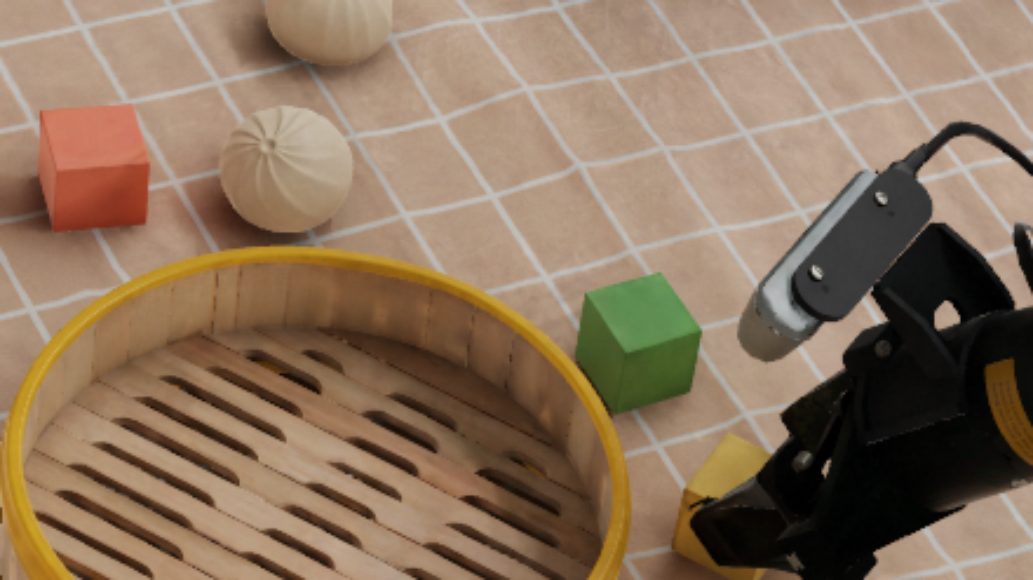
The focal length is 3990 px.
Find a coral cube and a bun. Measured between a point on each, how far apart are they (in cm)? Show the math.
Coral cube: at (116, 160), depth ≈ 152.5 cm
Bun: at (308, 177), depth ≈ 154.1 cm
Gap across the image ≈ 7.2 cm
Depth gap = 154.1 − 152.5 = 1.6 cm
Total distance = √(gap across the image² + depth gap²) = √(7.2² + 1.6²) = 7.4 cm
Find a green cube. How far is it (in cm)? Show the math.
Location: (639, 318)
Edges: (620, 282), (656, 403)
Size in pixels = √((656 − 620)² + (403 − 282)²) = 126 px
Actual size ≈ 4.9 cm
Distance = focal length × actual size / size in pixels = 3990 × 4.9 / 126 = 155.2 cm
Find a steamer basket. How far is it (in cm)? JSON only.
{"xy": [466, 372], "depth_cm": 149.1}
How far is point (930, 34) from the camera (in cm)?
170.6
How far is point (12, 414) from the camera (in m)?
1.39
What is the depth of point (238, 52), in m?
1.63
